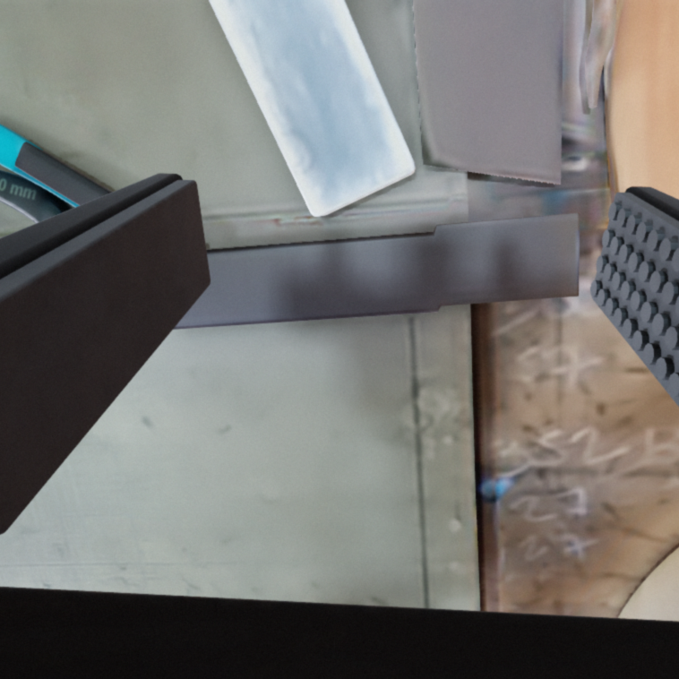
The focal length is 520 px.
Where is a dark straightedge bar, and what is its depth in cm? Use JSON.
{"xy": [459, 278], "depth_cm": 28.9}
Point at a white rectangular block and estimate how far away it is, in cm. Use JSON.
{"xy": [310, 43], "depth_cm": 25.1}
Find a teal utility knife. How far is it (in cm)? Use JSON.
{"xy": [2, 150], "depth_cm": 29.3}
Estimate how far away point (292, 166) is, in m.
0.267
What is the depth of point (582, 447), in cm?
34.9
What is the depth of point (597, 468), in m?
0.352
